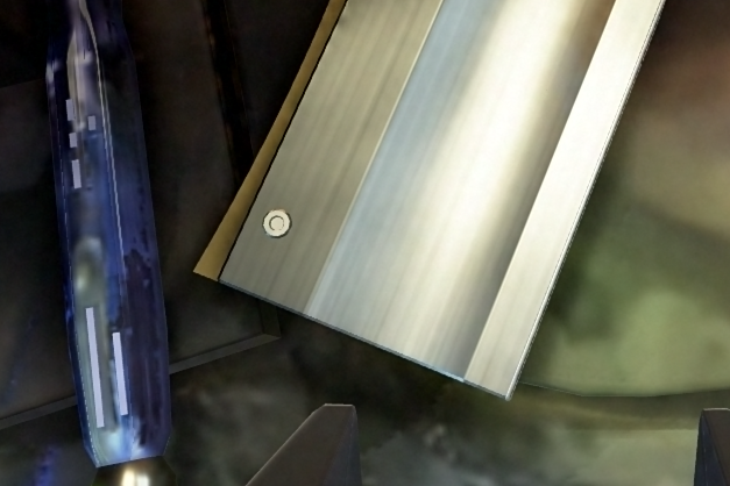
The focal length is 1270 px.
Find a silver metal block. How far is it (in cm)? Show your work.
Position in the image: (438, 257)
Endpoints: (297, 74), (590, 194)
Size in the image = √((590 - 297)² + (194 - 74)²) = 317 px
True size ≈ 4.7 cm
Depth = focal length · true size / size in the image = 1270 · 4.7 / 317 = 18.8 cm
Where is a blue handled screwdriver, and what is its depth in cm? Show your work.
Position in the image: (90, 223)
Endpoints: (57, 209), (152, 201)
Size in the image = √((152 - 57)² + (209 - 201)²) = 95 px
True size ≈ 1.3 cm
Depth = focal length · true size / size in the image = 1270 · 1.3 / 95 = 17.4 cm
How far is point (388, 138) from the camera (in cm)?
18.1
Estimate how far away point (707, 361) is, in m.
0.188
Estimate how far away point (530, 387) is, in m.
0.199
